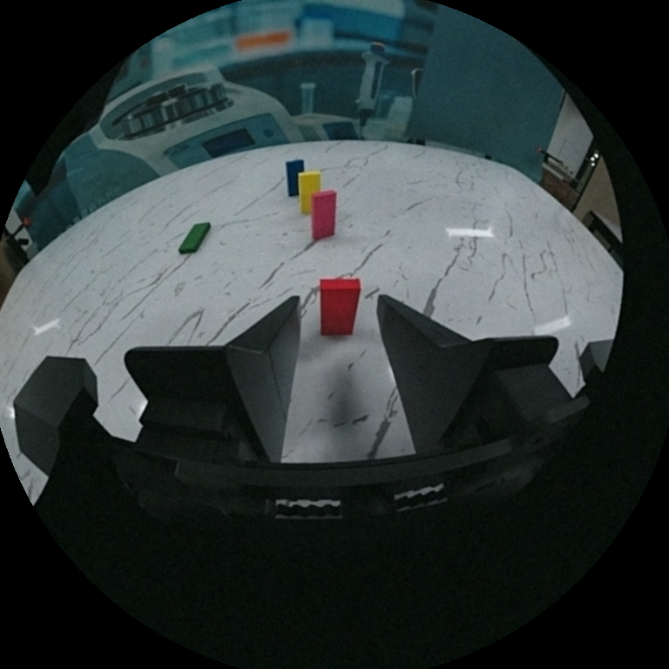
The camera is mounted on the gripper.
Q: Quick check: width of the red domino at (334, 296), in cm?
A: Just about 2.0 centimeters.
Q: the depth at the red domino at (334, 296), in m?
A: 0.115 meters or so.
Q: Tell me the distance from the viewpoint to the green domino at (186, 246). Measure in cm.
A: The depth is 18.4 centimeters.
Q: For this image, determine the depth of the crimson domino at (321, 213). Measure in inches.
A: 6.9 inches or so.
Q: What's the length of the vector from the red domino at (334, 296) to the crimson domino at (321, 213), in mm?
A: Roughly 99 millimeters in a straight line.
